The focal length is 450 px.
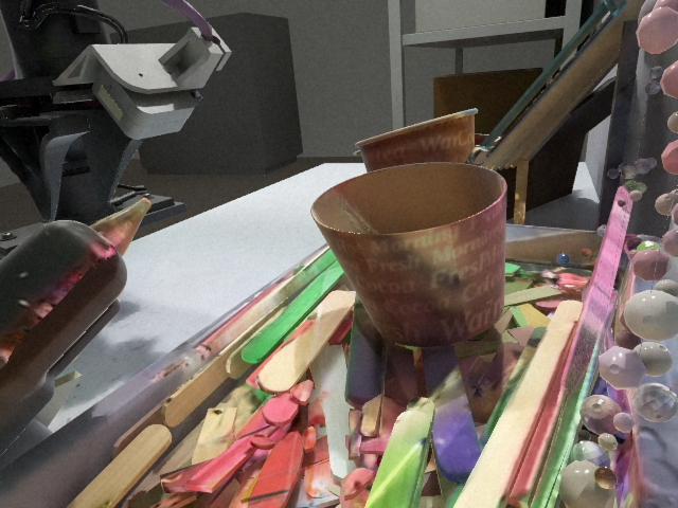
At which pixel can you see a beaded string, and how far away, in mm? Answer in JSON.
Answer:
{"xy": [644, 308], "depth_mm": 76}

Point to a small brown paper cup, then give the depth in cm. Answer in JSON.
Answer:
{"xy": [405, 235], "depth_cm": 13.8}

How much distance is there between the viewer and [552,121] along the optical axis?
0.323 metres

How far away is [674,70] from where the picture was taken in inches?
3.50

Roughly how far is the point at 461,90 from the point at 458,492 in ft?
4.944

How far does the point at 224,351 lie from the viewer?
16.9 cm

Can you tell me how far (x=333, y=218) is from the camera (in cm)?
18.6

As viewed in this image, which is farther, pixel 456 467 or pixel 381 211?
pixel 381 211

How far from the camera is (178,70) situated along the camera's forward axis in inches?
10.74

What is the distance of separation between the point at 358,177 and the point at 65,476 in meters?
0.146

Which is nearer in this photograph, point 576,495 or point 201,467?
point 576,495

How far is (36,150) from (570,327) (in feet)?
1.138

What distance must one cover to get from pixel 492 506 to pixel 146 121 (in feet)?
0.809

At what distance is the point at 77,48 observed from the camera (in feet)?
0.950

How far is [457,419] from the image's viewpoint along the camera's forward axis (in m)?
0.126

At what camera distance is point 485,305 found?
0.515 ft

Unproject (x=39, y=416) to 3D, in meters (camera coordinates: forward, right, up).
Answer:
(0.155, -0.102, -0.056)

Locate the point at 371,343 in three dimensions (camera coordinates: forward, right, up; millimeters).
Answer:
(174, 12, -34)

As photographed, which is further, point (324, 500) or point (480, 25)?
point (480, 25)
